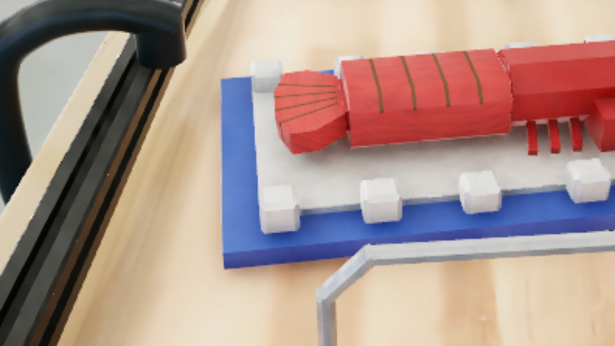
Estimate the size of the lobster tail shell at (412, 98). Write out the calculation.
Actual span ~ 6.4 cm
Opposite edges: (347, 104), (510, 89)
Span in the image = sqrt((510 - 347)**2 + (104 - 89)**2) = 164 px
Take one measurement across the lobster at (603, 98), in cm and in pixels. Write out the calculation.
Actual span ~ 4.5 cm
Opposite edges: (599, 42), (608, 151)
Span in the image = sqrt((608 - 599)**2 + (151 - 42)**2) = 109 px
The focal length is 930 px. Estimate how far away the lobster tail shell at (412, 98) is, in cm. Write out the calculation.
Depth = focal length * actual span / span in the image = 930 * 6.4 / 164 = 36.3 cm
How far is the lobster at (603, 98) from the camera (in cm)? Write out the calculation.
Depth = focal length * actual span / span in the image = 930 * 4.5 / 109 = 38.4 cm
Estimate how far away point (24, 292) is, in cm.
29.9
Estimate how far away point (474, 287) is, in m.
0.320
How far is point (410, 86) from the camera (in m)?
0.360
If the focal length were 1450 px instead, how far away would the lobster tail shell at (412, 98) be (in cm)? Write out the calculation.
Depth = focal length * actual span / span in the image = 1450 * 6.4 / 164 = 56.6 cm
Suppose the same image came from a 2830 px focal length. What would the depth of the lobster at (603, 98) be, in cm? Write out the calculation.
Depth = focal length * actual span / span in the image = 2830 * 4.5 / 109 = 116.8 cm
